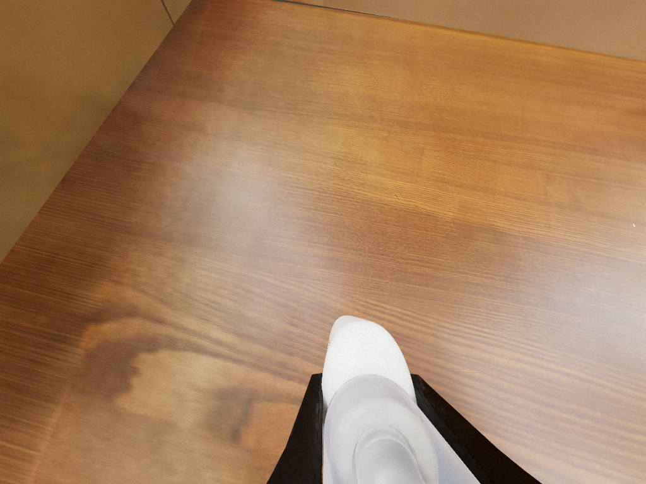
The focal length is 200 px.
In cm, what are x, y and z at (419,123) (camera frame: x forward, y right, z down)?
(28.9, 14.2, -17.3)

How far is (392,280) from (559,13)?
1.693 feet

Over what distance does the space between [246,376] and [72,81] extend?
40.5 centimetres

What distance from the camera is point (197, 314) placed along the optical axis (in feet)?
0.677

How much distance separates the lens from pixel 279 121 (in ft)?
0.940

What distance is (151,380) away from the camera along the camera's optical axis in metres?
0.188

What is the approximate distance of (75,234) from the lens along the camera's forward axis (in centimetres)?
23.1

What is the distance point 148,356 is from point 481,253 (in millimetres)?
371

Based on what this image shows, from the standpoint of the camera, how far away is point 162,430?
0.177 meters

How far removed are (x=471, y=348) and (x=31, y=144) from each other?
0.526 m

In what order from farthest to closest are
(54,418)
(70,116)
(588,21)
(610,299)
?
(588,21), (70,116), (610,299), (54,418)

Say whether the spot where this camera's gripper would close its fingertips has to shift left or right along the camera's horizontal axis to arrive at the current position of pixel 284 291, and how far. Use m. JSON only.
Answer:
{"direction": "left", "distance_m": 0.059}

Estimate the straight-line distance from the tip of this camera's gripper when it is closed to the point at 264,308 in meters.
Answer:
0.149

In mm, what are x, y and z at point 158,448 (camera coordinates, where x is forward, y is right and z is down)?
(173, -144, 181)

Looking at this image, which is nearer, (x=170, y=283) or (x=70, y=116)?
(x=170, y=283)

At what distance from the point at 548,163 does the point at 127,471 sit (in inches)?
22.58

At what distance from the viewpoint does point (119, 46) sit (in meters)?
0.280

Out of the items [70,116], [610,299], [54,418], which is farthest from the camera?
[70,116]

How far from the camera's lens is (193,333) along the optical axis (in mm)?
201

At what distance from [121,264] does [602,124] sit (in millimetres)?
676

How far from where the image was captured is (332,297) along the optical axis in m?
0.214

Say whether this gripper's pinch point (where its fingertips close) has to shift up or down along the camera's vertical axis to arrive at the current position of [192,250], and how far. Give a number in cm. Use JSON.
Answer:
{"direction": "up", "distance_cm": 5.1}

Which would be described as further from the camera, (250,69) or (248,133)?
(250,69)

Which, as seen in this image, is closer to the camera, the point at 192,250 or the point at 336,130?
the point at 192,250

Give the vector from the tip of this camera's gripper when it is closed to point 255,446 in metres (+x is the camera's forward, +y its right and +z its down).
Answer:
(0.091, -0.076, 0.120)

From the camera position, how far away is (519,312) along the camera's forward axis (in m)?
0.211

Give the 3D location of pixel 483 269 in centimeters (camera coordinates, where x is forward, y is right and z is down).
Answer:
(22.5, 18.3, 3.1)
